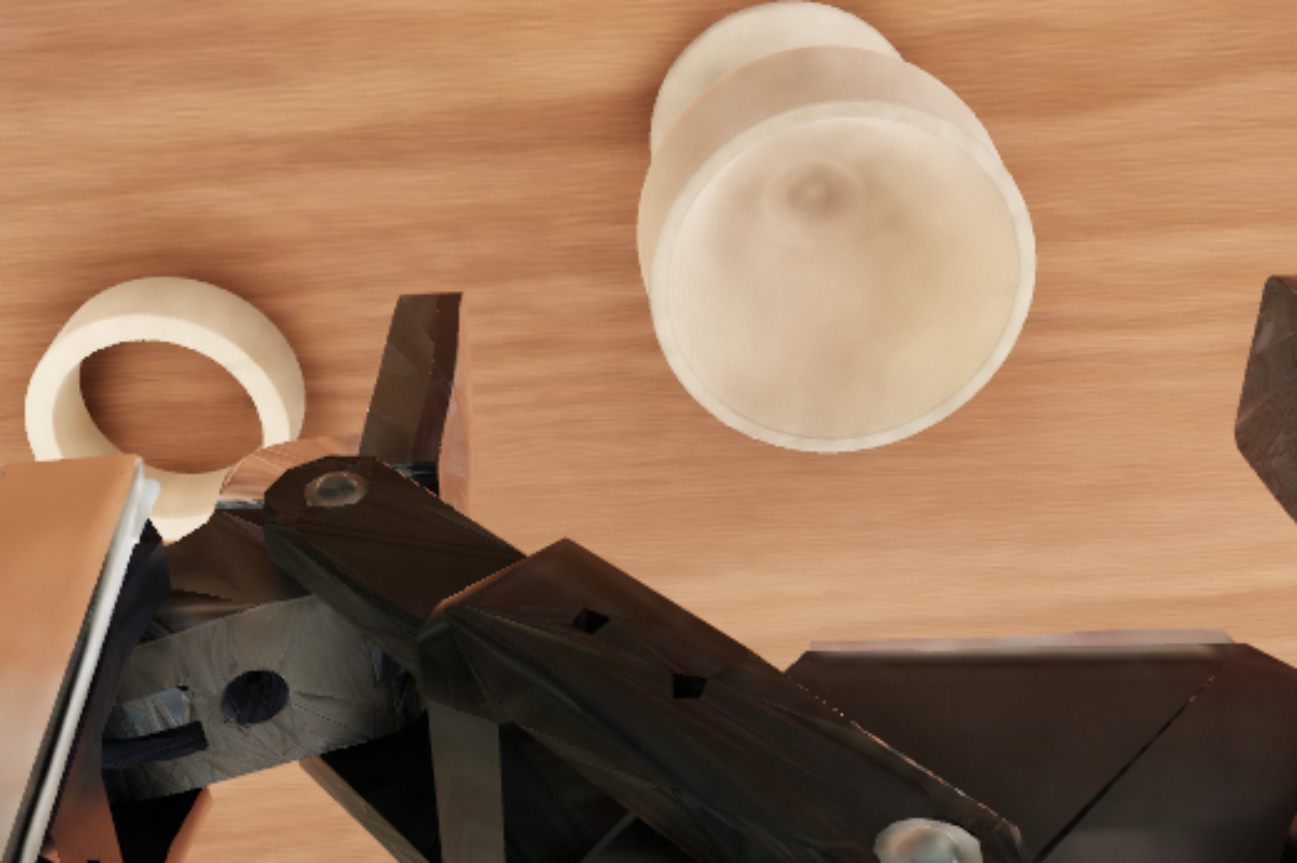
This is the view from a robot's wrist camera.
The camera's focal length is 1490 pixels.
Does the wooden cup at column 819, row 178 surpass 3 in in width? no
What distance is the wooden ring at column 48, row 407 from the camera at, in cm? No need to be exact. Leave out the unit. 23
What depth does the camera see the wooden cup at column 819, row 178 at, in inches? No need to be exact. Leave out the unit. 8
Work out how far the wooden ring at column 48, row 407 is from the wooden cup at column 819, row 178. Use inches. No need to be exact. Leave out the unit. 5
